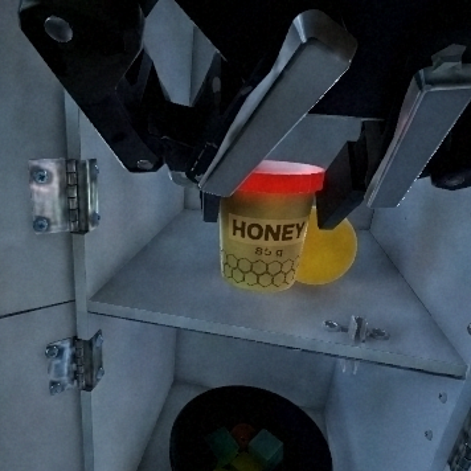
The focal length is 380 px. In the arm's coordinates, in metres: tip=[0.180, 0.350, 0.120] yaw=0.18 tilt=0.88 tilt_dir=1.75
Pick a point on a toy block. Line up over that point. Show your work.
Toy block: at (212, 450)
Going straight down, the gripper lands at: (254, 279)
Gap right in the picture ≈ 0.010 m, after correcting for the viewing angle (in raw pixels, the point is left of the landing spot)
Gap up in the picture ≈ 0.164 m, after correcting for the viewing angle (in raw pixels, the point is below the landing spot)
Picture right, in the arm's axes = (cos(yaw), sin(yaw)) = (cos(0.18), sin(0.18)) = (0.984, 0.179)
Picture up, in the arm's axes = (-sin(yaw), cos(yaw)) = (-0.179, 0.984)
Move = gap right × picture right + gap up × picture up = 0.010 × (0.984, 0.179) + 0.164 × (-0.179, 0.984) = (-0.020, 0.163) m
New position = tip + move = (0.180, 0.350) + (-0.020, 0.163) = (0.160, 0.513) m
Distance to move = √((-0.020)² + 0.163²) = 0.164 m
Already lined up (within 0.02 m)? 0.164 ≥ 0.02, so no
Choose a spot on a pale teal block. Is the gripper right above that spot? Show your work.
Pale teal block: at (265, 443)
Going straight down, the gripper lands at: (254, 279)
Gap right in the picture ≈ 0.073 m
Gap up in the picture ≈ 0.166 m, after correcting for the viewing angle (in raw pixels, the point is below the landing spot)
Picture right, in the arm's axes = (cos(yaw), sin(yaw)) = (cos(0.18), sin(0.18)) = (0.984, 0.179)
Picture up, in the arm's axes = (-sin(yaw), cos(yaw)) = (-0.179, 0.984)
Move = gap right × picture right + gap up × picture up = 0.073 × (0.984, 0.179) + 0.166 × (-0.179, 0.984) = (0.042, 0.176) m
New position = tip + move = (0.180, 0.350) + (0.042, 0.176) = (0.222, 0.526) m
Distance to move = √(0.042² + 0.176²) = 0.181 m
Lined up (within 0.02 m)? 0.181 ≥ 0.02, so no
